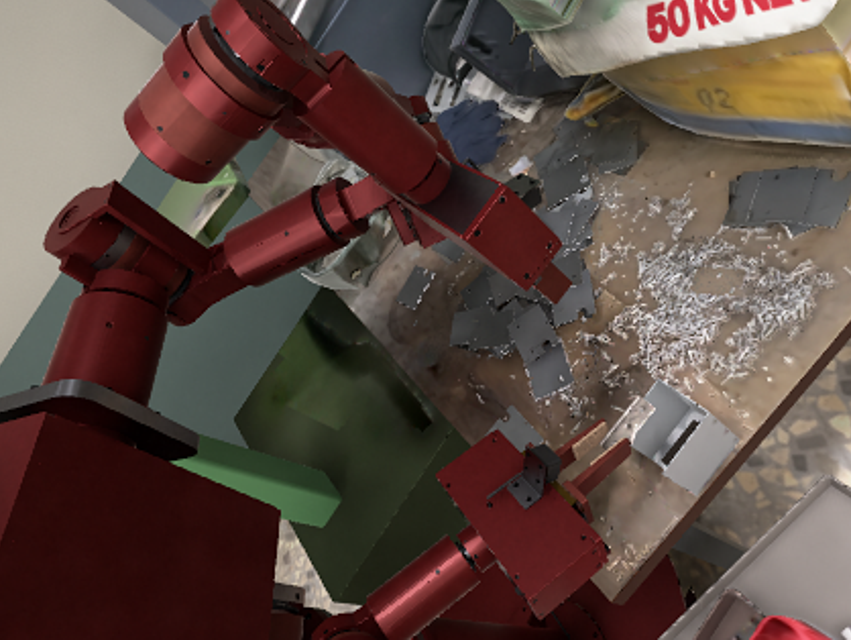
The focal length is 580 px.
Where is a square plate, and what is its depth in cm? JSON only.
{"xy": [552, 188], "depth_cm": 92.7}
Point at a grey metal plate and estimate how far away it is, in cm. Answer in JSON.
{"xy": [562, 308], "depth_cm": 80.8}
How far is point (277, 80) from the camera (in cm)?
30.9
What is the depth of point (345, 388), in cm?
155.3
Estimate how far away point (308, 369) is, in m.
1.698
